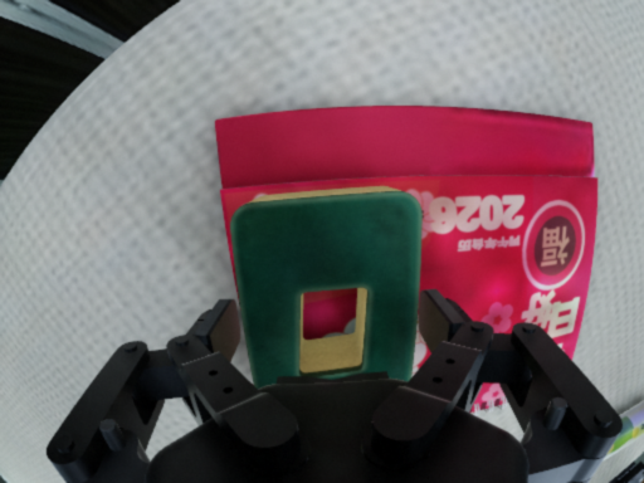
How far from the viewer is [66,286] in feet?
0.541

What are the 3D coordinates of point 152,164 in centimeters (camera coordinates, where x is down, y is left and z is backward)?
(-4.0, 8.8, -14.9)

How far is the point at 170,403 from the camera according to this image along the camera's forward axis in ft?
0.606

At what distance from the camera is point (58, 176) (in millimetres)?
148

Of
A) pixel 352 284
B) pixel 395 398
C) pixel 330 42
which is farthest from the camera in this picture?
pixel 330 42

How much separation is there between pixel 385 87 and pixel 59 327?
261 millimetres

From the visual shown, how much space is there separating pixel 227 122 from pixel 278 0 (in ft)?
0.232

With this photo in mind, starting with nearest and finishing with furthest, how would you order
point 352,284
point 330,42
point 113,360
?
point 113,360
point 352,284
point 330,42

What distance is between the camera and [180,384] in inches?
3.77

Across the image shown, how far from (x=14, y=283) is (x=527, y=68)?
37.5 cm

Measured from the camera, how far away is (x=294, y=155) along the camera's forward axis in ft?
0.464

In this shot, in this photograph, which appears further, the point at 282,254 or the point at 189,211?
the point at 189,211

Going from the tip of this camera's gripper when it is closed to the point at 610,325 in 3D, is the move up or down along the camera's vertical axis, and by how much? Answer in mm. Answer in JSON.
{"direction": "down", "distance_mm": 34}

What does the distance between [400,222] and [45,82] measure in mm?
837

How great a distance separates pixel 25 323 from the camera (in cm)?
17.3

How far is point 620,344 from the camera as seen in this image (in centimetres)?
18.2

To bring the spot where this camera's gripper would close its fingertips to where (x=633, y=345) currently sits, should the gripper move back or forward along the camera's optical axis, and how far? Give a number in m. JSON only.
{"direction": "forward", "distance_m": 0.034}

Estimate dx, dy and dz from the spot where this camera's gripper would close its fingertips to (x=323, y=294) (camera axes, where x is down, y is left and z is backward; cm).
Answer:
(-0.7, 0.2, -0.1)

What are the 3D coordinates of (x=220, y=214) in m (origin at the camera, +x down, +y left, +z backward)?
(-0.014, 0.051, -0.156)

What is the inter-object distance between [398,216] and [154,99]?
135mm

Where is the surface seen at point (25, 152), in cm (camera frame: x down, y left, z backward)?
(-5.9, 19.7, -14.4)

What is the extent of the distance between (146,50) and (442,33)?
0.156 meters

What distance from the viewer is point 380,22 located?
5.25 inches

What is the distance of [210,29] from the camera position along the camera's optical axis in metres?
0.133

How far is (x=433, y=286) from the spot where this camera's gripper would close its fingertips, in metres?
0.053

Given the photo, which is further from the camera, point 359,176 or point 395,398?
point 359,176

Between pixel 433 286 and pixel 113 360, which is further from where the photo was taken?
pixel 433 286
